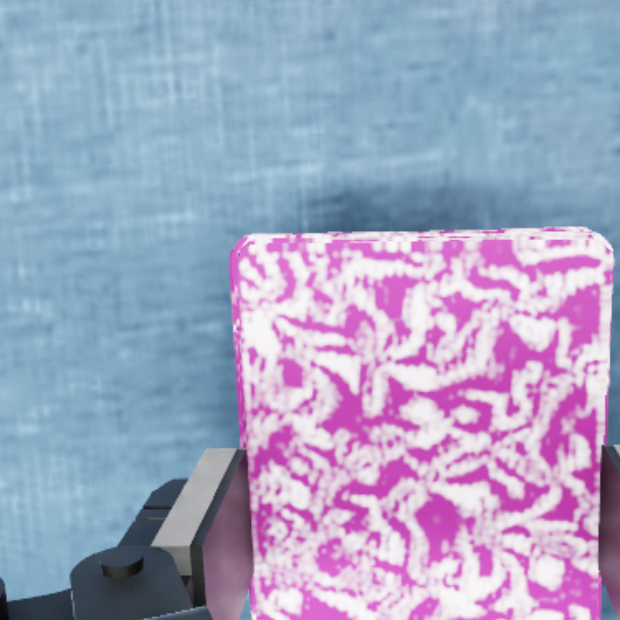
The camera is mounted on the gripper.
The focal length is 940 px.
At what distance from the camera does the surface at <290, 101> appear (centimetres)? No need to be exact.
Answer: 17
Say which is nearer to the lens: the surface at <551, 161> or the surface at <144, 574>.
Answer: surface at <144, 574>
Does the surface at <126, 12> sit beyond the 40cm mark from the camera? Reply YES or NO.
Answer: NO
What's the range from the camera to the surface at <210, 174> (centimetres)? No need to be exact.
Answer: 17
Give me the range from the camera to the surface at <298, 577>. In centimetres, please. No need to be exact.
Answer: 16
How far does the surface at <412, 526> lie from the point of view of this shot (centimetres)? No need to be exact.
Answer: 15
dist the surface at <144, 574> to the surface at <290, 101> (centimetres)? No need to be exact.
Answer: 9
